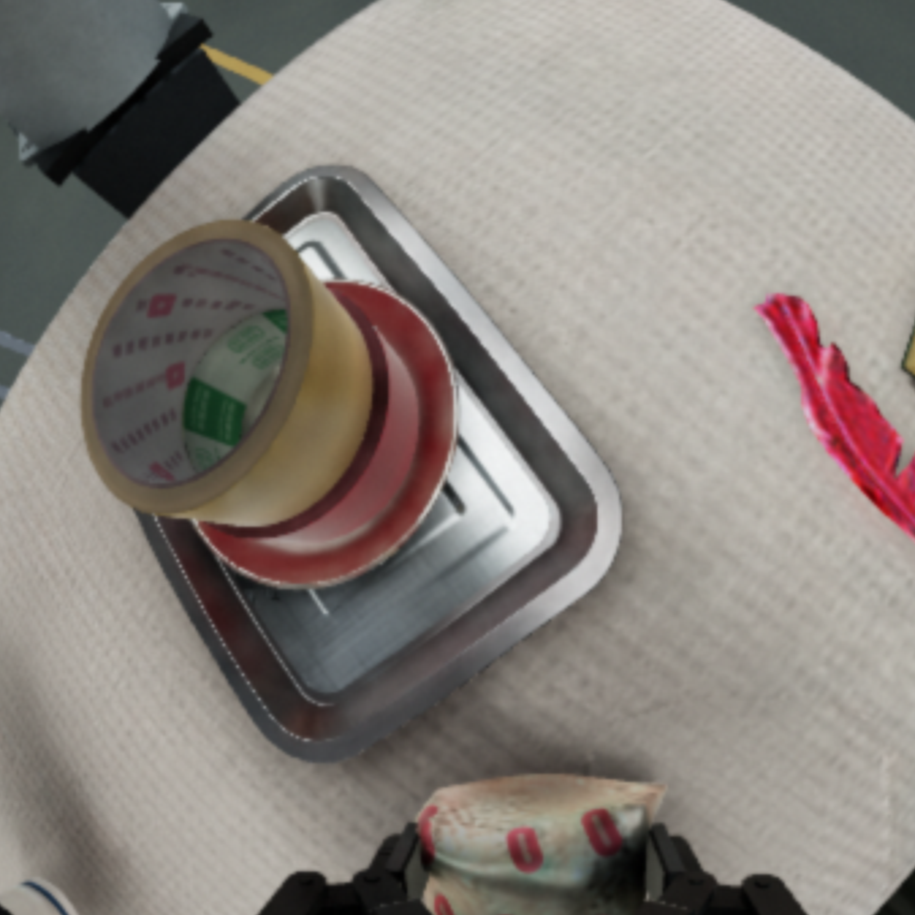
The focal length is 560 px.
Query: I need the distance from the fingertips to the red feather @ [832, 384].
a. 150.3 centimetres
b. 23.0 centimetres
c. 43.0 centimetres
d. 80.4 centimetres
Result: b
Query: I want to know the distance between the gripper fingertips and the red tape roll @ [362, 500].
a. 14.1 centimetres
b. 6.4 centimetres
c. 2.9 centimetres
d. 1.3 centimetres
Result: a
